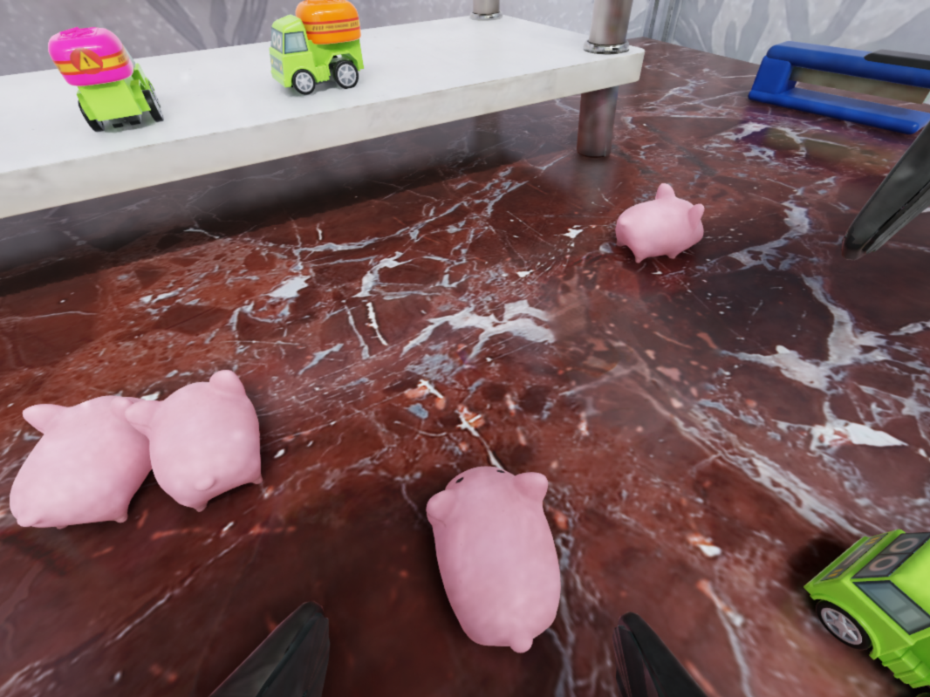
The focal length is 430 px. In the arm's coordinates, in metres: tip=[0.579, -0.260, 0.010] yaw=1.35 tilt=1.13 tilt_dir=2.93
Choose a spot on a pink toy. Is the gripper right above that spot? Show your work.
Pink toy: at (502, 597)
Where the gripper would land: (472, 665)
Offset right in the picture: about 0.007 m
Offset up in the picture: about 0.008 m
Picture right, in the arm's axes = (cos(yaw), sin(yaw)) = (cos(1.35), sin(1.35)) = (0.219, 0.976)
Picture up, in the arm's axes = (-sin(yaw), cos(yaw)) = (-0.976, 0.219)
Move = offset right * picture right + offset up * picture up = 0.007 * (0.219, 0.976) + 0.008 * (-0.976, 0.219) = (-0.006, 0.009) m
Target = tip + move = (0.579, -0.260) + (-0.006, 0.009) = (0.573, -0.251) m
Distance to move = sqrt((-0.006)^2 + 0.009^2) = 0.011 m
Lined up (within 0.02 m)? 0.011 < 0.02, so yes
